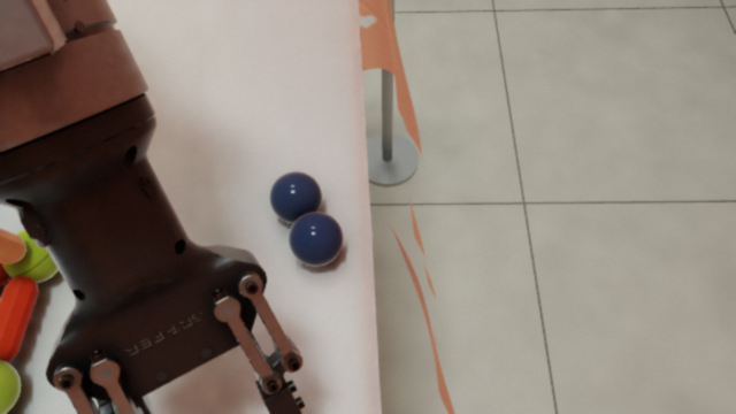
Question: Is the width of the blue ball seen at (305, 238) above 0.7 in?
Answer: Yes

